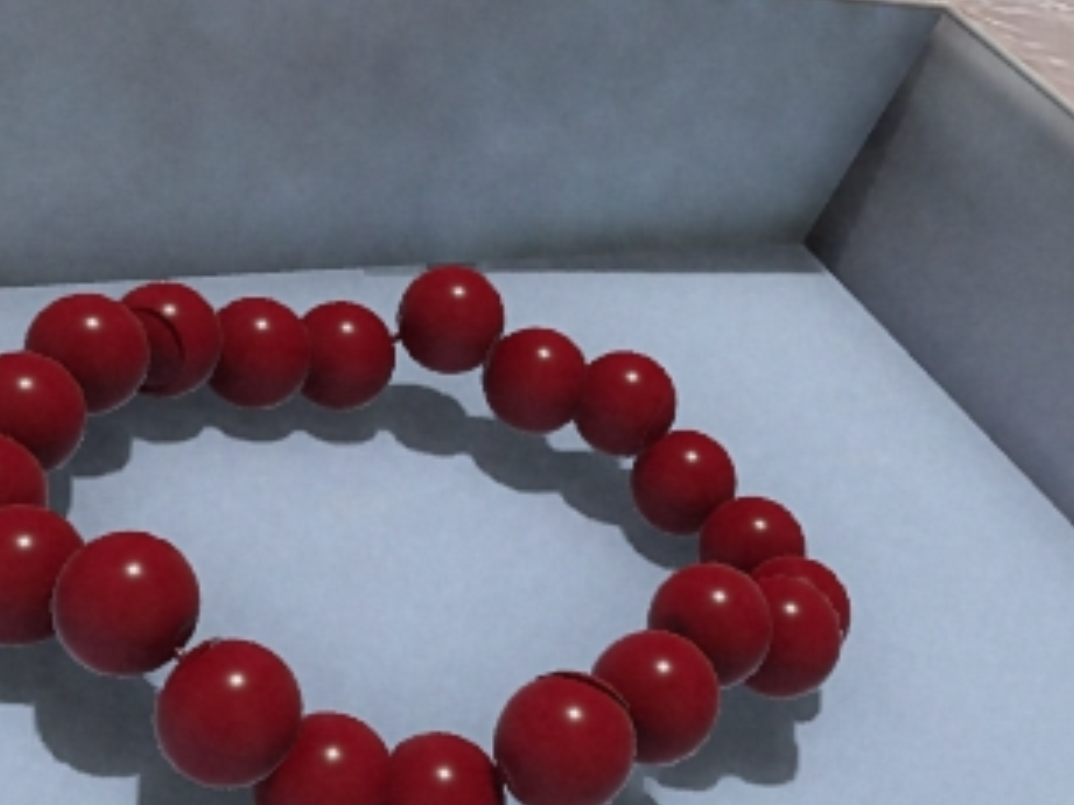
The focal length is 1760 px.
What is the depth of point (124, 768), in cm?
11.9
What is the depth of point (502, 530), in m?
0.153
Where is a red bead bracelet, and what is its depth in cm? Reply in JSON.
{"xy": [585, 722], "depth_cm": 11.5}
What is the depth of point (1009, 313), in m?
0.195
